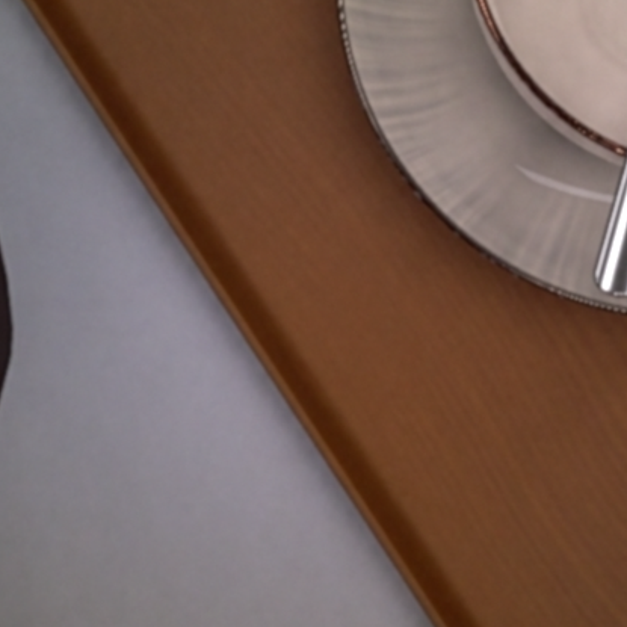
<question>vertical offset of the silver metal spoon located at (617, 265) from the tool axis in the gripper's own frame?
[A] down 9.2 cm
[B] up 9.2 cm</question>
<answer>[A] down 9.2 cm</answer>
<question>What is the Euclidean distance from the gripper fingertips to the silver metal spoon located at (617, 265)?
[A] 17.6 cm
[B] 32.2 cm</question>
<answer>[A] 17.6 cm</answer>
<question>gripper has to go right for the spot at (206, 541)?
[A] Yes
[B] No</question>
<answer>[B] No</answer>
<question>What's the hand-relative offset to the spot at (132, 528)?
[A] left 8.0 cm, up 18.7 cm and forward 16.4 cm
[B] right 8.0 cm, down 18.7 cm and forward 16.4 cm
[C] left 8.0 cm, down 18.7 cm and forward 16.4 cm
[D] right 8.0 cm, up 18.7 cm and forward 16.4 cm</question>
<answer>[C] left 8.0 cm, down 18.7 cm and forward 16.4 cm</answer>
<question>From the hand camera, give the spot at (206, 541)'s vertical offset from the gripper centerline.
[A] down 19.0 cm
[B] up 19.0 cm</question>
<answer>[A] down 19.0 cm</answer>
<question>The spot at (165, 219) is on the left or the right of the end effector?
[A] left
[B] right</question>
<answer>[A] left</answer>
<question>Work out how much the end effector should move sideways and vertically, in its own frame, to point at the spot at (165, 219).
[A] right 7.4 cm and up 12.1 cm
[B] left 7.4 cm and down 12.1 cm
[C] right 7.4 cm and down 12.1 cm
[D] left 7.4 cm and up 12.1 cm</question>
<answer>[B] left 7.4 cm and down 12.1 cm</answer>
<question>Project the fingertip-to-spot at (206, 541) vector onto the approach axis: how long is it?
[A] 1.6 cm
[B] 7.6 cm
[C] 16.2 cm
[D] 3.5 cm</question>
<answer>[C] 16.2 cm</answer>
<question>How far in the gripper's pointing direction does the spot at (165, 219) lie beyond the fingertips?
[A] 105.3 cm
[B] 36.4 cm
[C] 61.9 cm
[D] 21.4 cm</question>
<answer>[D] 21.4 cm</answer>
